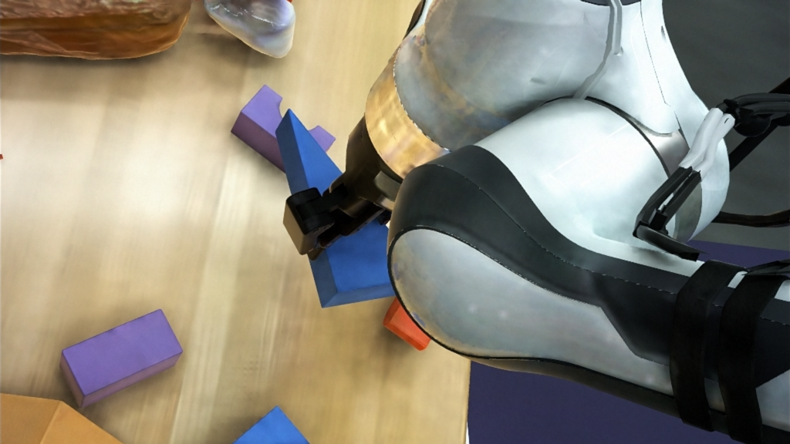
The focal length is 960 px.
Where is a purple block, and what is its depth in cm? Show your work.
Location: (89, 373)
Opposite edges: (67, 381), (173, 332)
Apparent size = √((173 − 67)² + (381 − 332)²) = 117 px
Actual size ≈ 7.9 cm
Depth = focal length × actual size ÷ apparent size = 960 × 7.9 ÷ 117 = 64.8 cm
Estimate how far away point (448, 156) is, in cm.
42.2
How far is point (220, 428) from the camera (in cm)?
71.5
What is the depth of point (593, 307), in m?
0.367
